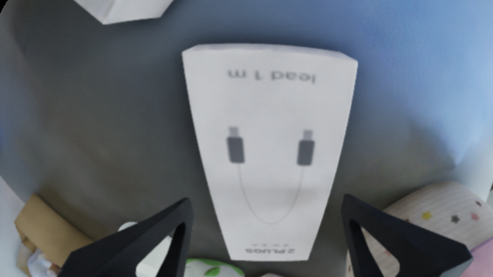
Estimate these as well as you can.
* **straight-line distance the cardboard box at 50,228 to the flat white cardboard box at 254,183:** 0.336m
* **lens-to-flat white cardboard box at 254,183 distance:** 0.118m
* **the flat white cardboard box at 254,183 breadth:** 0.074m
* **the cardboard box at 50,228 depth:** 0.177m
